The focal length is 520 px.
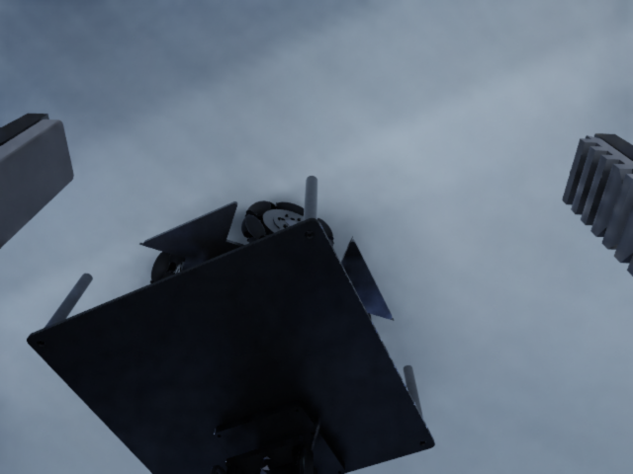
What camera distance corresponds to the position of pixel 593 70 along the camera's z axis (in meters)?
0.916

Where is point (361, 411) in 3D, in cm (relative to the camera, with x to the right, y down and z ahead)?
(7.6, 29.3, 87.6)

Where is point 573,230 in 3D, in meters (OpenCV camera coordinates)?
(0.528, -0.013, 1.073)

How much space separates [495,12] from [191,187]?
2.078 feet

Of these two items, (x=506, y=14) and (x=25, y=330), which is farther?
(x=25, y=330)

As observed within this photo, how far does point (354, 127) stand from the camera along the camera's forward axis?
0.971 meters

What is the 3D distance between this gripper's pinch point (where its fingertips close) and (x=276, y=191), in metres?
0.946

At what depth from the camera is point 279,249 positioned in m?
0.722

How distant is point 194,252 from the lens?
0.940 metres

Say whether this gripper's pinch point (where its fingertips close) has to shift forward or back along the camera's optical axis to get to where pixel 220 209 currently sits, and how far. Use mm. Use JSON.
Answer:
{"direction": "forward", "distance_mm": 802}

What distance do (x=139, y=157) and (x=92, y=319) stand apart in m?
0.353

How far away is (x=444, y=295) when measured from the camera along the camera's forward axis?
3.796ft

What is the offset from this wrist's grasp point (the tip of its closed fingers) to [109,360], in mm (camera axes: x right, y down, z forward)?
(-329, 211, 730)

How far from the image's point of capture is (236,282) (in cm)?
75.0

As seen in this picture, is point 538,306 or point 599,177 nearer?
point 599,177

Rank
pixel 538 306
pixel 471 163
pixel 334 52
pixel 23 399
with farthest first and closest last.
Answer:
pixel 23 399 → pixel 538 306 → pixel 471 163 → pixel 334 52

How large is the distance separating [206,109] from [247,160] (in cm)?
12.2

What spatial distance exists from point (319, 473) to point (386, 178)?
56.1 centimetres

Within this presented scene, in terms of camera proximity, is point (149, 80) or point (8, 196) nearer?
point (8, 196)

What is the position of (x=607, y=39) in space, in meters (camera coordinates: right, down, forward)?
(0.498, -0.337, 0.891)

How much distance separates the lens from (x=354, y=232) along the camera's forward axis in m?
1.080

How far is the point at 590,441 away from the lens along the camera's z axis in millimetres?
1386

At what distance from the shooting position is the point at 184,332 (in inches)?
31.34

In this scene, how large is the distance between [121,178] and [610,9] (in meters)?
0.926

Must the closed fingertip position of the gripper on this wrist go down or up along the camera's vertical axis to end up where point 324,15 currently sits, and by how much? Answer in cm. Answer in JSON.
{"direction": "up", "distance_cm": 35.8}

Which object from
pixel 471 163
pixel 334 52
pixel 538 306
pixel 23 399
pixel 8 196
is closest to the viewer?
pixel 8 196

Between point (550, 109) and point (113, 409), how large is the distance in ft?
3.063
